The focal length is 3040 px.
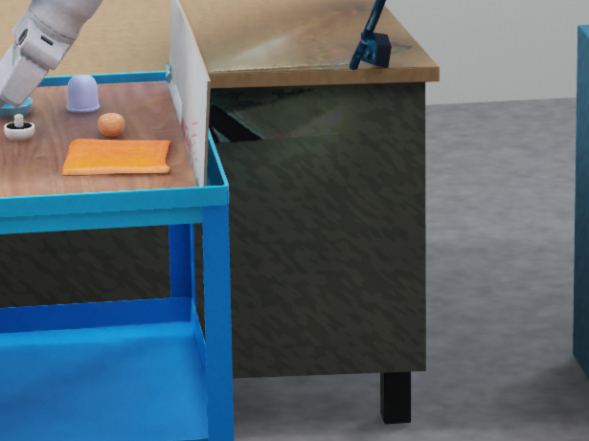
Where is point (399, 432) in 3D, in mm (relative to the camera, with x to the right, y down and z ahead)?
(192, 388, 5546)

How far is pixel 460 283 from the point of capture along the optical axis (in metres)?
6.293

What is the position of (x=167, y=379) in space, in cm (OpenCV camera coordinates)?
(-20.0, 25.0, 478.5)

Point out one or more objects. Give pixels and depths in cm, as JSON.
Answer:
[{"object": "pale lavender cup", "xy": [79, 96], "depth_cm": 471.1}, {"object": "orange cloth", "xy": [87, 164], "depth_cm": 444.1}]

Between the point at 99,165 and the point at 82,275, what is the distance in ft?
3.272

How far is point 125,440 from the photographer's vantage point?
455.4 cm

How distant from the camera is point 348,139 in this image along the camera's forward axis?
535.7 cm

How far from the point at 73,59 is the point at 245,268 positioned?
1.579 ft

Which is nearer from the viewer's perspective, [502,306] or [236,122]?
[236,122]

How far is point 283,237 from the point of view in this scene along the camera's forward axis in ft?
17.746

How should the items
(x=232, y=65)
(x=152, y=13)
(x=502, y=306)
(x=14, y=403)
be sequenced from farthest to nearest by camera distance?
(x=502, y=306) → (x=152, y=13) → (x=232, y=65) → (x=14, y=403)

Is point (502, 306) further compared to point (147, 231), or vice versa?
point (502, 306)

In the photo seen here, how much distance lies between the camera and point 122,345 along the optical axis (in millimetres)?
4926

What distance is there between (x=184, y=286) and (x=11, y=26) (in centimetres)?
82.5

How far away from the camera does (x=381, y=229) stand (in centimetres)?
541.5

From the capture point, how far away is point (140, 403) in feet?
15.396

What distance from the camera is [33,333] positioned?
498.6 cm

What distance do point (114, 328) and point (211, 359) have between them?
62.2 cm
